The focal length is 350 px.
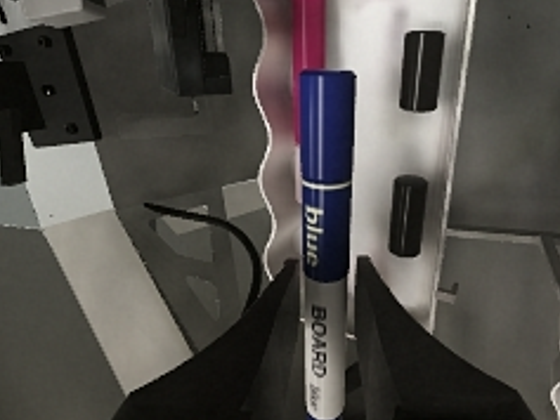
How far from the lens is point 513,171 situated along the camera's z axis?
2.292 ft

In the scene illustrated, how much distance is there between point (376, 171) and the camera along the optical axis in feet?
0.55

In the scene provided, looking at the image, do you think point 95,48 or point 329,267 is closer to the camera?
point 329,267

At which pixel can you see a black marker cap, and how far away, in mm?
(419, 53), 123 mm

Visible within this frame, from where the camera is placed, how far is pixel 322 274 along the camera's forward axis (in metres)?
0.11

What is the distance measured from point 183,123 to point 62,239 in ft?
0.49

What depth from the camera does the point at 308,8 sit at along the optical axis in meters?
0.14

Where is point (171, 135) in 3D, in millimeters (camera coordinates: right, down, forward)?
(-95, -74, 343)

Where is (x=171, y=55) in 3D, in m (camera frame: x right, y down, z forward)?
(-0.027, -0.042, 0.096)

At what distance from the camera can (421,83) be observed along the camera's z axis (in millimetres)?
126

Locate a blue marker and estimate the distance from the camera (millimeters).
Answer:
[329, 265], 111 millimeters

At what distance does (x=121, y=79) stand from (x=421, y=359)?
31.3 cm

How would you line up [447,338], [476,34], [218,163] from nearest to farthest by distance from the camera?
[218,163], [476,34], [447,338]

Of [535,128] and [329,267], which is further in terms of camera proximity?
[535,128]

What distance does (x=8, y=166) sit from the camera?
15.5 cm

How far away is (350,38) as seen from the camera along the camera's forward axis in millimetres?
149

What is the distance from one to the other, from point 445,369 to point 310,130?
0.06 metres

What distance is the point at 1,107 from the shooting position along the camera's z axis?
275 mm

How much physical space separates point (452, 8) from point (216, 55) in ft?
0.31
